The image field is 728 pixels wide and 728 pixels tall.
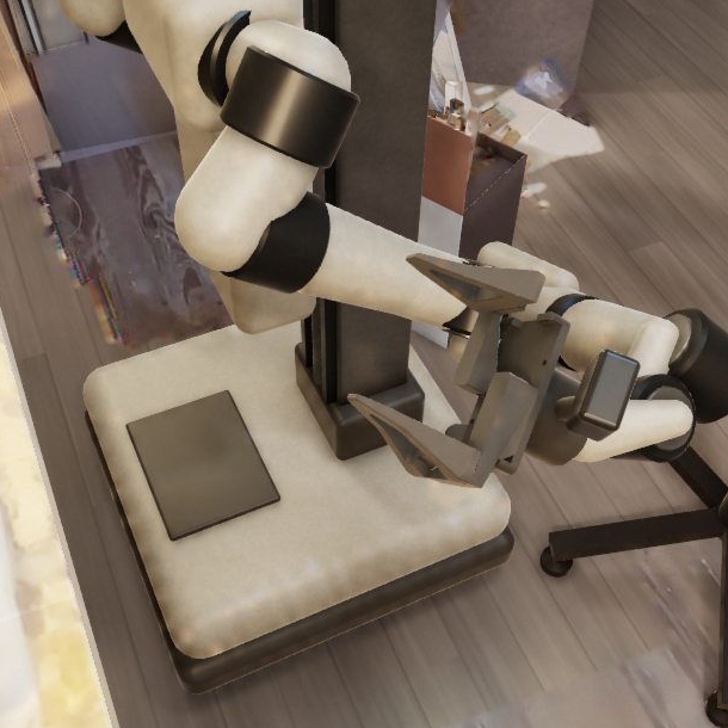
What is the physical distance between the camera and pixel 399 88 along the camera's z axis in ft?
3.18

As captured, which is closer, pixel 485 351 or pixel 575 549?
pixel 485 351

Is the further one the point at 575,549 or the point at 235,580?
the point at 575,549

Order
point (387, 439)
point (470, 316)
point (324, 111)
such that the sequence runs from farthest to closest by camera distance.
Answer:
point (470, 316) → point (324, 111) → point (387, 439)

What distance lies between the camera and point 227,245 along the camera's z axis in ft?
2.57

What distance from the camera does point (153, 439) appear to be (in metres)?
1.37

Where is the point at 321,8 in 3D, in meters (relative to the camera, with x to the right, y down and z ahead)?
(-0.037, -0.309, 0.881)

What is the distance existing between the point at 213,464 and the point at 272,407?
12.5 cm

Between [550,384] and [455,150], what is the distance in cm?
89.2

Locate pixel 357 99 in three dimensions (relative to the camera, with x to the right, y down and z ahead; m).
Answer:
(-0.005, -0.204, 0.782)

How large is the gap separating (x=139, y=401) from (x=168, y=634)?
1.063 feet

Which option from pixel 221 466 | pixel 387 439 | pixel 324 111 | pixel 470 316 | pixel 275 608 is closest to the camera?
pixel 387 439

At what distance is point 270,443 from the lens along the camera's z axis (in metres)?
1.38

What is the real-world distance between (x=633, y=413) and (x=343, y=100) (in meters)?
0.33

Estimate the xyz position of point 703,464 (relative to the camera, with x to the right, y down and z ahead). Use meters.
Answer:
(0.510, 0.152, 1.501)

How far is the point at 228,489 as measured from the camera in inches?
51.90

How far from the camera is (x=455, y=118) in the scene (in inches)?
59.60

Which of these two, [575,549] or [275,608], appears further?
[575,549]

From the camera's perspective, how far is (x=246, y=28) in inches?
31.18

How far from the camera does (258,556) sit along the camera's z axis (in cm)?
126.4

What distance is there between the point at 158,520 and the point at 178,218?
60.5 centimetres

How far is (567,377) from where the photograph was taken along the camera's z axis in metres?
0.63

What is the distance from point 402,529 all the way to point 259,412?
0.27m
